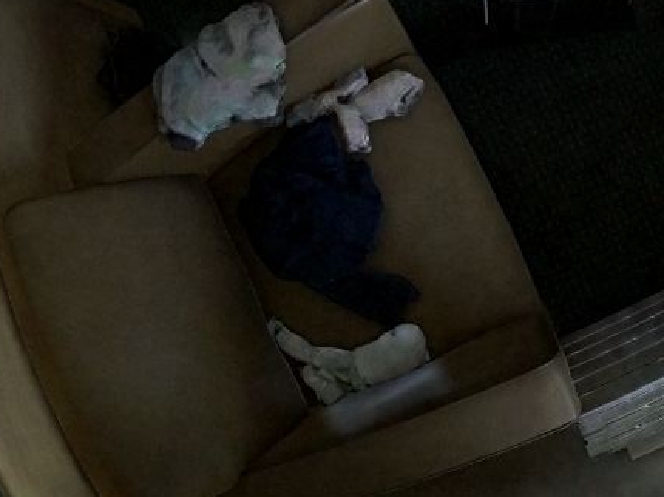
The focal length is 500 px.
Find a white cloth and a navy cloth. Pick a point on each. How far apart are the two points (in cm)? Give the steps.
White cloth: pixel (335, 369), depth ~ 94.0 cm
Navy cloth: pixel (291, 212), depth ~ 86.3 cm
Offset in the image plane ~ 30.6 cm
Depth offset = 94.0 - 86.3 = 7.7 cm
Distance = sqrt(offset in the image plane**2 + depth offset**2) = sqrt(30.6**2 + 7.7**2) = 31.6 cm
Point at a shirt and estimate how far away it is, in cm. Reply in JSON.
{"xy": [212, 73], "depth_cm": 67.8}
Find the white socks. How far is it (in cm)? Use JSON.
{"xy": [397, 102], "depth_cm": 85.6}
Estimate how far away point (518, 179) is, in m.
1.283
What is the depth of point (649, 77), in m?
1.179
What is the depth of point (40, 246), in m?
0.645
